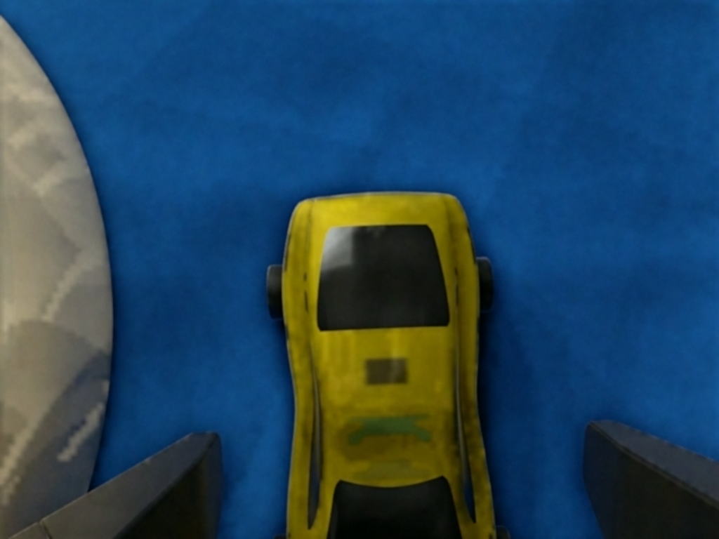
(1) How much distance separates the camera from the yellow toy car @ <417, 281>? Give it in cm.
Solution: 10.9 centimeters
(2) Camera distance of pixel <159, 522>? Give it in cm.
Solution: 7.9 centimeters
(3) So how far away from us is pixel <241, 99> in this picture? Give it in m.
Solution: 0.135 meters
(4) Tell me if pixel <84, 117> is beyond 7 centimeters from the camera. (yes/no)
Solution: Yes
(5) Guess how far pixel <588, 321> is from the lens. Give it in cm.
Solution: 12.7 centimeters
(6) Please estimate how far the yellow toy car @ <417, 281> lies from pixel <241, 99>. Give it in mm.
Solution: 53 millimeters
